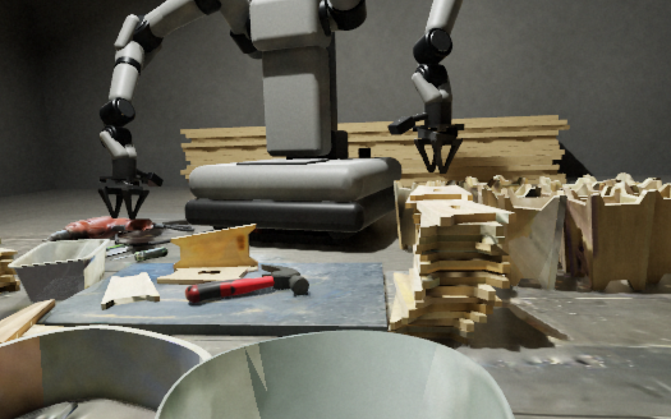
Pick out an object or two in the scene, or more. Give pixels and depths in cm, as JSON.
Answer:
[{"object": "plastic nail tub", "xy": [68, 272], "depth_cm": 76.3}, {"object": "wooden box", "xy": [614, 244], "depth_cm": 74.0}]

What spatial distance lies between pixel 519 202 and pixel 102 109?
96.5 centimetres

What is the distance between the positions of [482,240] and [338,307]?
22.1cm

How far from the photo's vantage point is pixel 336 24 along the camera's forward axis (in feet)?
3.88

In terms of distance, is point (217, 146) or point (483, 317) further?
point (217, 146)

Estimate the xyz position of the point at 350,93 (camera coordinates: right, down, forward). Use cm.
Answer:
(9.2, -70.0, 283.4)

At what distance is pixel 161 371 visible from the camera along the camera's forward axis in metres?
0.42

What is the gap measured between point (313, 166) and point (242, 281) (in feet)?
1.41

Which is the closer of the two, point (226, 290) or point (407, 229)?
point (226, 290)

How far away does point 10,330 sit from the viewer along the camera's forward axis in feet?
1.86

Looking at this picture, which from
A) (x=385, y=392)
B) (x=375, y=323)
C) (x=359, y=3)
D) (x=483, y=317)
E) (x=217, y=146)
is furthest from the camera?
(x=217, y=146)

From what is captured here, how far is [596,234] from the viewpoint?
73.8cm

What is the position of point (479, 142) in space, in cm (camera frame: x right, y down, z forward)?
(77.5, -35.9, 251.5)

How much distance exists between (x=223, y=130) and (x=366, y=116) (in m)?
0.86

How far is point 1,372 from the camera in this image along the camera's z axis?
1.365ft

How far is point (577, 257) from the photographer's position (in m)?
0.80

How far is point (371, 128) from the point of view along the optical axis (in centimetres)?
246.0

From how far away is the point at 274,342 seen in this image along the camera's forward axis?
1.247 ft
